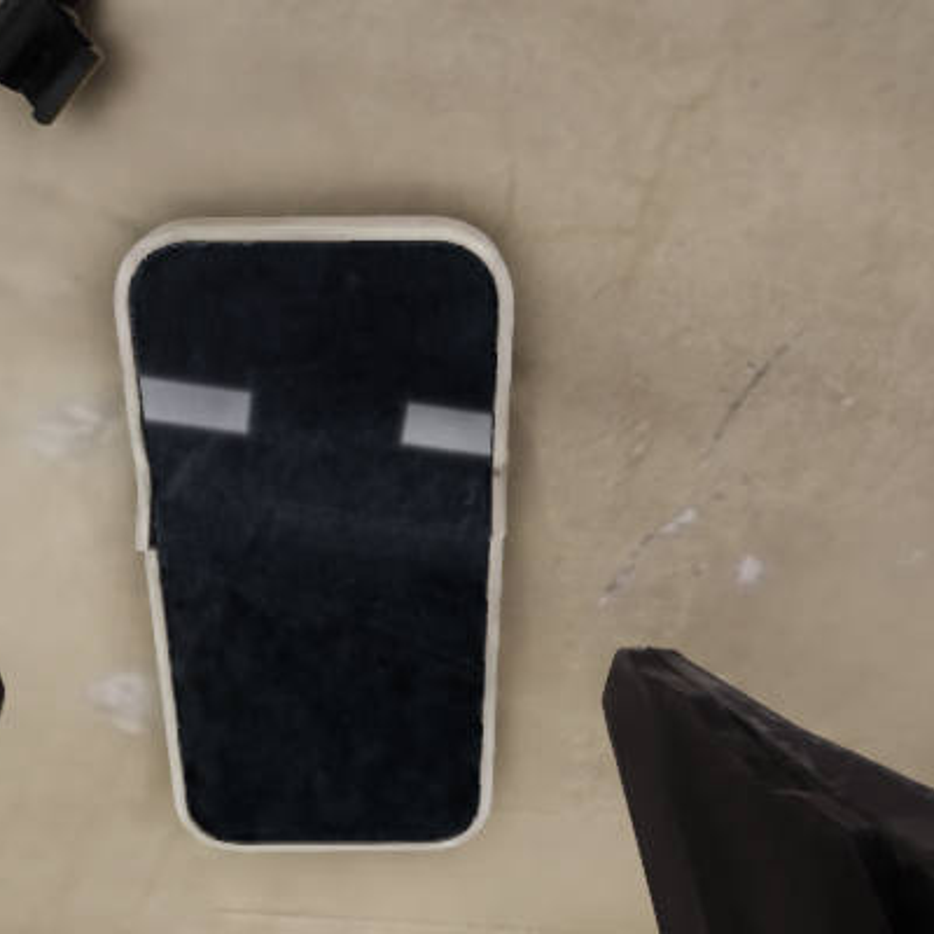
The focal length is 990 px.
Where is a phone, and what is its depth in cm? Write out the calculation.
Location: (367, 337)
Endpoints: (135, 535), (506, 531)
Size in pixels = sqrt((506 - 135)^2 + (535 - 531)^2) = 371 px
Actual size: about 7.7 cm
Distance from the camera = focal length * actual size / size in pixels = 990 * 7.7 / 371 = 20.5 cm
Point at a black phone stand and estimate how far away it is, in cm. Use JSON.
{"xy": [66, 57], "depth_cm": 17.2}
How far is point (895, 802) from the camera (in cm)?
8.9
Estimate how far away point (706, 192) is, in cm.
19.4
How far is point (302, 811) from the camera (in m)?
0.236
